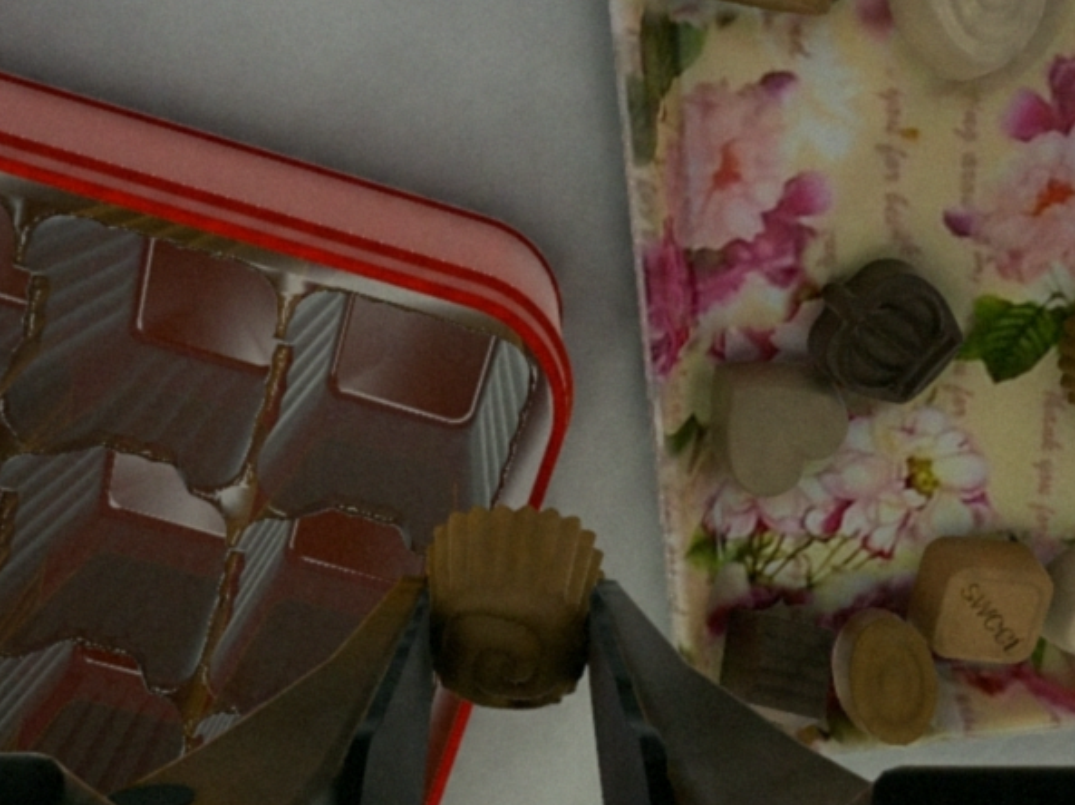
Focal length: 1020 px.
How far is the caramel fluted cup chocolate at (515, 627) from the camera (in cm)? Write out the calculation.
Actual size ≈ 2.6 cm
Edges: (515, 511), (515, 710)
Apparent size = 710 - 511 = 199 px
Depth = focal length · actual size / apparent size = 1020 · 2.6 / 199 = 13.3 cm
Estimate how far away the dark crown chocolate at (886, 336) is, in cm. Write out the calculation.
Actual size ≈ 2.8 cm
Edges: (833, 282), (932, 382)
Apparent size = √((932 - 833)² + (382 - 282)²) = 141 px
Depth = focal length · actual size / apparent size = 1020 · 2.8 / 141 = 20.3 cm
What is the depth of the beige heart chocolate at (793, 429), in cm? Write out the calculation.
Actual size ≈ 2.8 cm
Edges: (711, 429), (848, 429)
Apparent size = 848 - 711 = 137 px
Depth = focal length · actual size / apparent size = 1020 · 2.8 / 137 = 20.8 cm
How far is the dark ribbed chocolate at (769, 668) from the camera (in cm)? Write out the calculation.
Actual size ≈ 2.3 cm
Edges: (721, 660), (828, 678)
Apparent size = √((828 - 721)² + (678 - 660)²) = 109 px
Depth = focal length · actual size / apparent size = 1020 · 2.3 / 109 = 21.5 cm
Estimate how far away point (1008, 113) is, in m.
0.198
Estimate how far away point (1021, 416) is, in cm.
22.0
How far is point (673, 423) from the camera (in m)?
0.207
